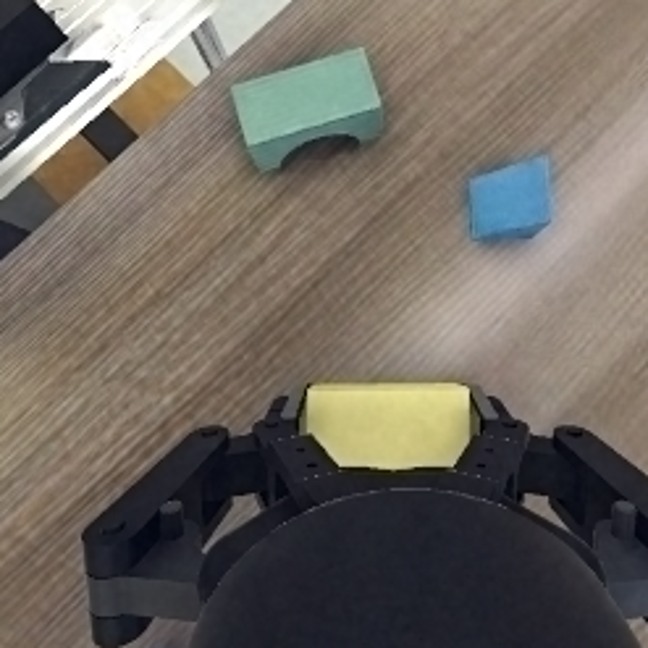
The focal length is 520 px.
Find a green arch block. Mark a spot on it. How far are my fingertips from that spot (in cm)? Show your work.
Where the fingertips would meet: pixel (386, 409), depth ≈ 21.0 cm
Green arch block: pixel (289, 119), depth ≈ 22.3 cm
Ahead = object depth − fingertip depth = 22.3 − 21.0 = 1.3 cm
Right of the fingertips ≈ -4.0 cm
Down from the fingertips ≈ -12.0 cm
Straight-line distance = √(ahead² + right² + down²) = √(1.3² + (-4.0)² + (-12.0)²) = 12.7 cm
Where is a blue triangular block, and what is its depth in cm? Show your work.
Location: (526, 187)
Opposite edges: (508, 168), (511, 238)
Apparent span = √((511 − 508)² + (238 − 168)²) = 70 px
True span ≈ 3.1 cm
Distance from the camera = focal length × true span / apparent span = 520 × 3.1 / 70 = 23.0 cm
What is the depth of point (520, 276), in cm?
24.4
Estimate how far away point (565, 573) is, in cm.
7.2
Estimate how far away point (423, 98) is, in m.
0.257
